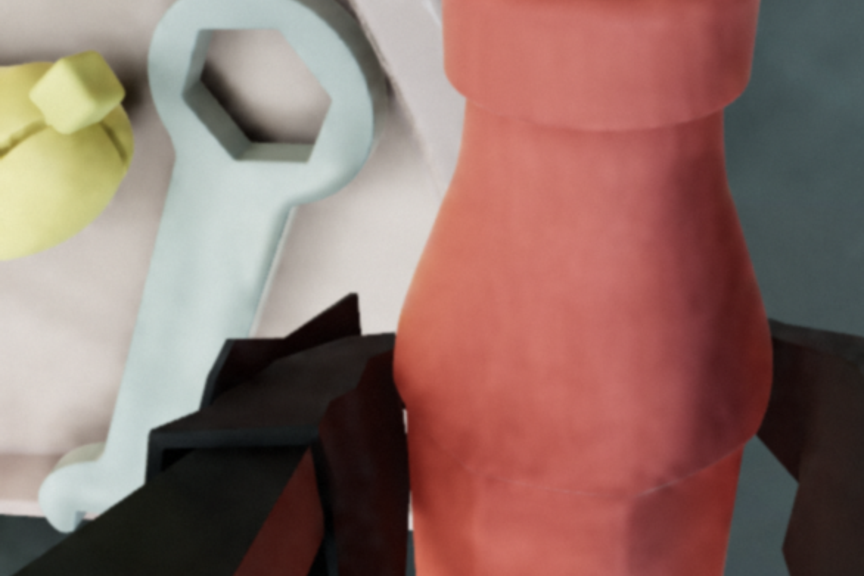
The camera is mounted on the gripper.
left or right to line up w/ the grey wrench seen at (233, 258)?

left

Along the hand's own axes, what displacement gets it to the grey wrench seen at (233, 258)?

5.2 cm to the left, 3.1 cm down, 8.0 cm forward

